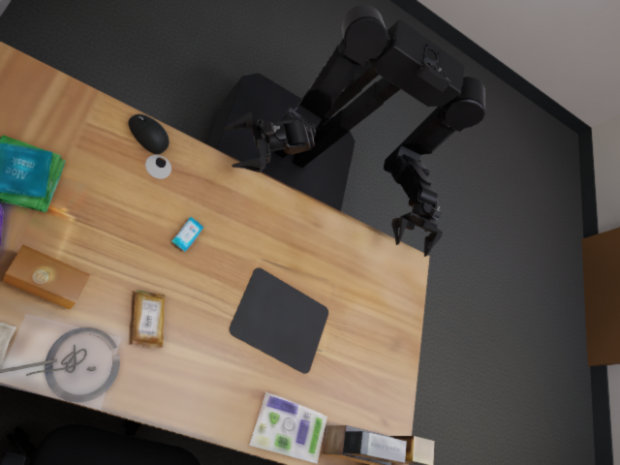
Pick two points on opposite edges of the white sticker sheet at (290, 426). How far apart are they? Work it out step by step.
Physical size ≈ 12.7 cm
Endpoints: (283, 454), (296, 404)
Apparent size = √((296 − 283)² + (454 − 404)²) = 52 px
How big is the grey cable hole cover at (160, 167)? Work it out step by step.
Physical size ≈ 6.8 cm
Endpoints: (145, 167), (171, 167)
Apparent size = 171 − 145 = 26 px
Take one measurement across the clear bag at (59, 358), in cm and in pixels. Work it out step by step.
Physical size ≈ 22.3 cm
Endpoints: (11, 347), (117, 373)
Apparent size = √((117 − 11)² + (373 − 347)²) = 109 px
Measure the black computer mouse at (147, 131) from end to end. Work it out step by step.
Physical size ≈ 12.0 cm
Endpoints: (132, 116), (166, 150)
Apparent size = √((166 − 132)² + (150 − 116)²) = 48 px
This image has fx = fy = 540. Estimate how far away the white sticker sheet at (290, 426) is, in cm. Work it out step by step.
Depth = focal length × physical size / apparent size = 540 × 12.7 / 52 = 131.9 cm
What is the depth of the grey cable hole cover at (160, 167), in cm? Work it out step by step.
Depth = focal length × physical size / apparent size = 540 × 6.8 / 26 = 141.2 cm
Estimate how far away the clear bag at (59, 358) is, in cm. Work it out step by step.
Depth = focal length × physical size / apparent size = 540 × 22.3 / 109 = 110.5 cm
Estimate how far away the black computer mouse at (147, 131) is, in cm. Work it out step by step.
Depth = focal length × physical size / apparent size = 540 × 12.0 / 48 = 135.0 cm
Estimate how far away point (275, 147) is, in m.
1.412
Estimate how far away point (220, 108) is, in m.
2.512
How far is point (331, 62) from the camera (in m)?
1.565
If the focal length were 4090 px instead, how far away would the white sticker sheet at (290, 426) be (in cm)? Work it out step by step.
Depth = focal length × physical size / apparent size = 4090 × 12.7 / 52 = 998.9 cm
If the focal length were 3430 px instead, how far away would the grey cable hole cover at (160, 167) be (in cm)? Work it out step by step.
Depth = focal length × physical size / apparent size = 3430 × 6.8 / 26 = 897.1 cm
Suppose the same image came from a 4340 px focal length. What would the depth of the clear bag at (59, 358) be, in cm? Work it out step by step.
Depth = focal length × physical size / apparent size = 4340 × 22.3 / 109 = 887.9 cm
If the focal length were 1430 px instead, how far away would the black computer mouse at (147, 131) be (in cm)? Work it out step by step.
Depth = focal length × physical size / apparent size = 1430 × 12.0 / 48 = 357.5 cm
